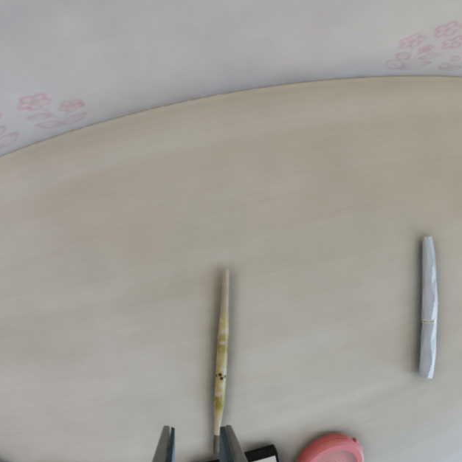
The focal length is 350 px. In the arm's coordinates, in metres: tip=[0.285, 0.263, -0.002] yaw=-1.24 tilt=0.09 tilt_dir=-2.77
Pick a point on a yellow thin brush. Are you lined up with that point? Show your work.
Yellow thin brush: pixel (225, 287)
Going straight down, the gripper lands at: (195, 402)
Gap right in the image ≈ 0.019 m
Gap up in the image ≈ 0.087 m
Image right, in the arm's axes = (cos(yaw), sin(yaw)) = (cos(-1.24), sin(-1.24)) = (0.325, -0.946)
Image up, in the arm's axes = (-sin(yaw), cos(yaw)) = (0.946, 0.325)
Move = gap right · image right + gap up · image up = 0.019 · (0.325, -0.946) + 0.087 · (0.946, 0.325) = (0.088, 0.010) m
Target = tip + move = (0.285, 0.263) + (0.088, 0.010) = (0.373, 0.273) m
Distance to move = √(0.088² + 0.010²) = 0.089 m
Lined up (within 0.02 m)? 0.089 ≥ 0.02, so no
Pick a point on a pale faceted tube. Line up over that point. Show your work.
Pale faceted tube: pixel (428, 316)
Going straight down, the gripper lands at: (195, 402)
Gap right in the image ≈ 0.186 m
Gap up in the image ≈ 0.061 m
Image right, in the arm's axes = (cos(yaw), sin(yaw)) = (cos(-1.24), sin(-1.24)) = (0.325, -0.946)
Image up, in the arm's axes = (-sin(yaw), cos(yaw)) = (0.946, 0.325)
Move = gap right · image right + gap up · image up = 0.186 · (0.325, -0.946) + 0.061 · (0.946, 0.325) = (0.118, -0.156) m
Target = tip + move = (0.285, 0.263) + (0.118, -0.156) = (0.403, 0.107) m
Distance to move = √(0.118² + (-0.156)²) = 0.196 m
Lined up already (within 0.02 m)? 0.196 ≥ 0.02, so no
